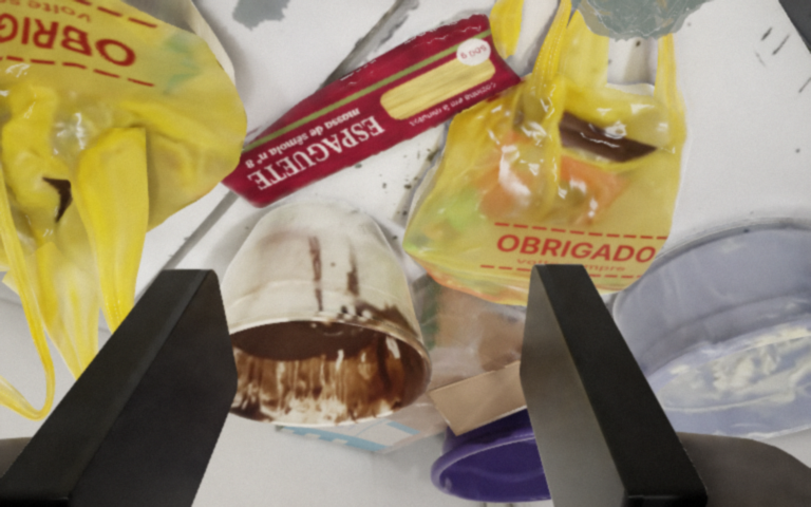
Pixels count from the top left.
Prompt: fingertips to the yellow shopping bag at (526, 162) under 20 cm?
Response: No.

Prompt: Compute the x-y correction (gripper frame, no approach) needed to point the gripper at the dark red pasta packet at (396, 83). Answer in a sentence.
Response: The sideways and vertical offset from the gripper's axis to the dark red pasta packet at (396, 83) is 0.3 cm to the left and 3.8 cm down.

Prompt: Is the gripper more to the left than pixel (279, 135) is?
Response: No.

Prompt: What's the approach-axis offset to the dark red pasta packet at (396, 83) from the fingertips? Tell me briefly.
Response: Looks like 37.2 cm.

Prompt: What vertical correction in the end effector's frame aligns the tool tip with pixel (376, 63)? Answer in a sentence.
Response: The up/down move of the end effector in its own frame that lines it up with pixel (376, 63) is 2.2 cm down.

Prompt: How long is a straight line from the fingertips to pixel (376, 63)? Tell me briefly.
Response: My estimate: 37.1 cm.

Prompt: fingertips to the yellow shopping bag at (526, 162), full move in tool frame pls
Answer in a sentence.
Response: The gripper should go 10.1 cm to the right, 9.6 cm down and 36.0 cm forward.

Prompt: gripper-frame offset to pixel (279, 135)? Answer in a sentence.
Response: The hand-frame displacement from the fingertips to pixel (279, 135) is 9.9 cm to the left, 8.1 cm down and 38.2 cm forward.

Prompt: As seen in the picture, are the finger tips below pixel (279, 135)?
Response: Yes.

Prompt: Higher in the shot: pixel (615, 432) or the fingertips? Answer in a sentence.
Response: In the shot, the fingertips appear higher than pixel (615, 432).

